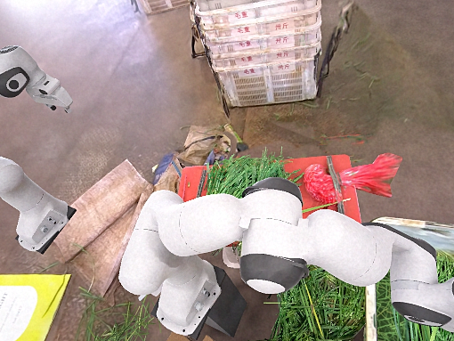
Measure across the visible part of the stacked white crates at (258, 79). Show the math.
Real size: about 56.2 cm
Edges: (224, 85), (317, 70)
Apparent size = sqrt((317 - 224)^2 + (85 - 70)^2) = 94 px
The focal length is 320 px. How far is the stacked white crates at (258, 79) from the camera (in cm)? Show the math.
Depth = focal length * real size / apparent size = 320 * 56.2 / 94 = 191.3 cm
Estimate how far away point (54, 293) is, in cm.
158.6
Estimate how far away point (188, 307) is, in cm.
92.6
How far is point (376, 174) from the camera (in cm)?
123.3
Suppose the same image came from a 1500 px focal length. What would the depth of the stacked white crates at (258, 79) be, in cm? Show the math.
Depth = focal length * real size / apparent size = 1500 * 56.2 / 94 = 896.8 cm
